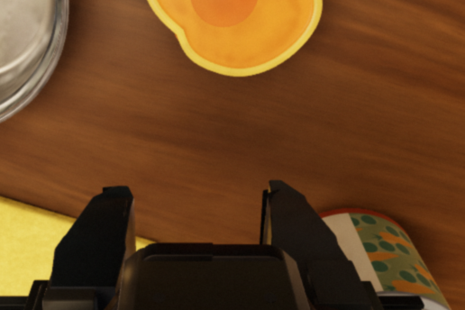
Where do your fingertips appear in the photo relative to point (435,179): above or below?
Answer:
Below
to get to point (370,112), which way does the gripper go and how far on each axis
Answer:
Right by 0.070 m; up by 0.005 m; forward by 0.068 m
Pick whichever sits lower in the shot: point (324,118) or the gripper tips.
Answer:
The gripper tips
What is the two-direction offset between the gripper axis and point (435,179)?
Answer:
Right by 0.101 m; down by 0.025 m
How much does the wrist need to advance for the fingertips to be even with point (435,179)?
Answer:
0.068 m
